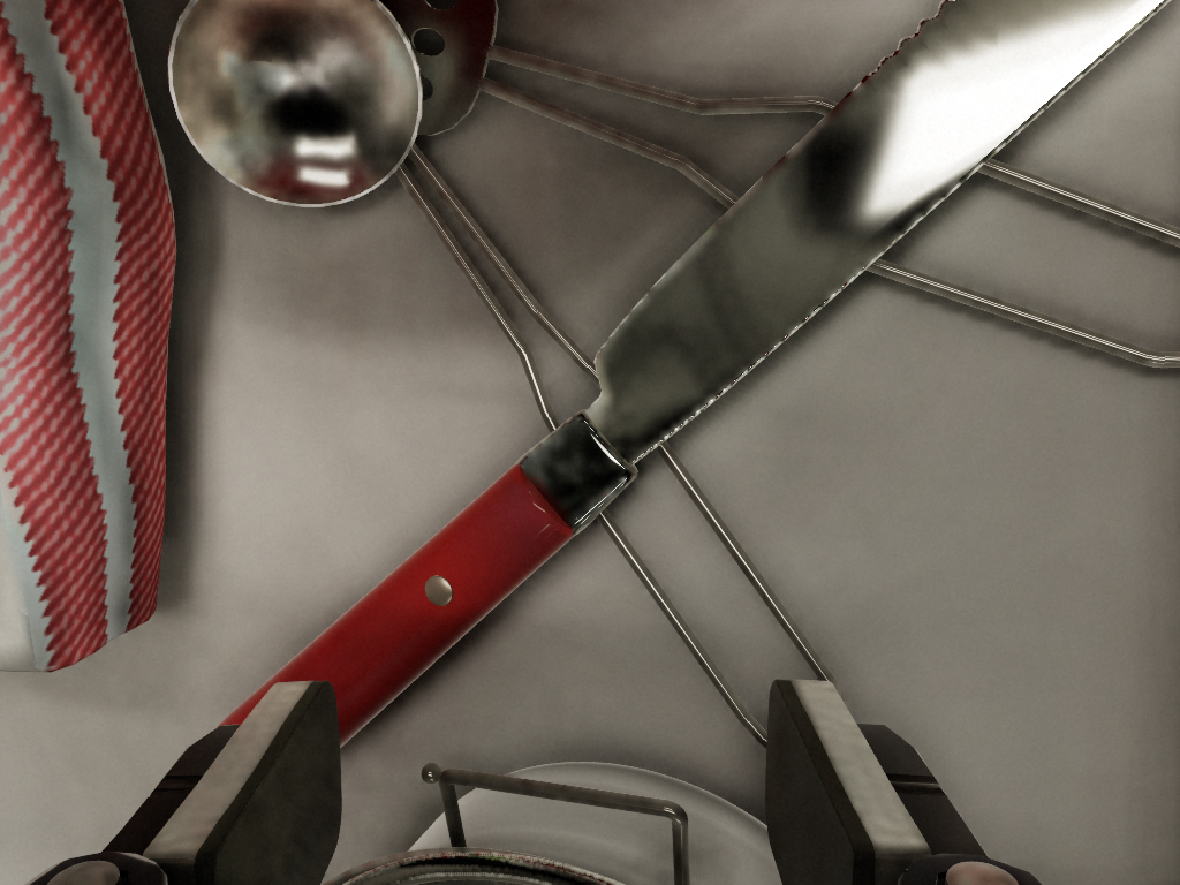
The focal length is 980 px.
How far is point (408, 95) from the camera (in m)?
0.138
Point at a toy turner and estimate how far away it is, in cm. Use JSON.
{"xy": [466, 38], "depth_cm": 13.6}
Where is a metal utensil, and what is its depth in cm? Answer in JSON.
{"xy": [254, 101], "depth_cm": 13.9}
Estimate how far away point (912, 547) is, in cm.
13.1
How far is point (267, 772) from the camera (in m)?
0.094
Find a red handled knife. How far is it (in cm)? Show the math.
Location: (795, 226)
Opposite edges: (638, 302), (722, 394)
Size in pixels = √((722 − 638)² + (394 − 302)²) = 125 px
Actual size ≈ 1.7 cm
Depth = focal length × actual size / size in pixels = 980 × 1.7 / 125 = 13.3 cm
